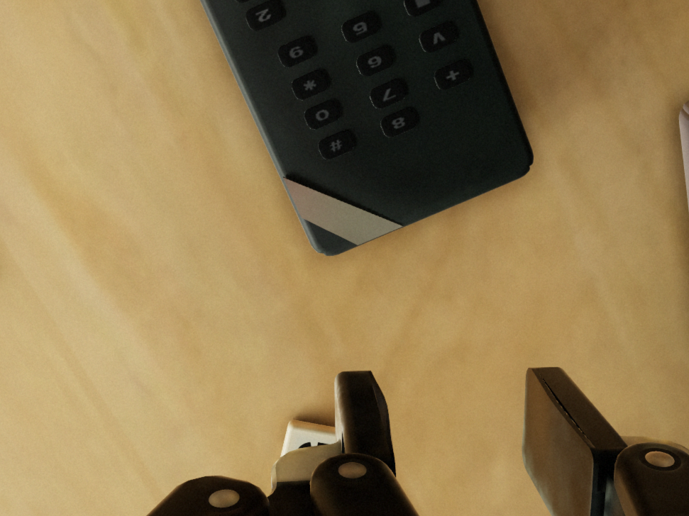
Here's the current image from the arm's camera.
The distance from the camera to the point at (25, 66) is 8.1 in.
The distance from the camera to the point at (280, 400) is 9.2 in.
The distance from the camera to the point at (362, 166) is 7.4 in.
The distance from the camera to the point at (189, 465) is 9.4 in.
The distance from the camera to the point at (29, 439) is 9.1 in.
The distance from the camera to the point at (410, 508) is 4.4 in.
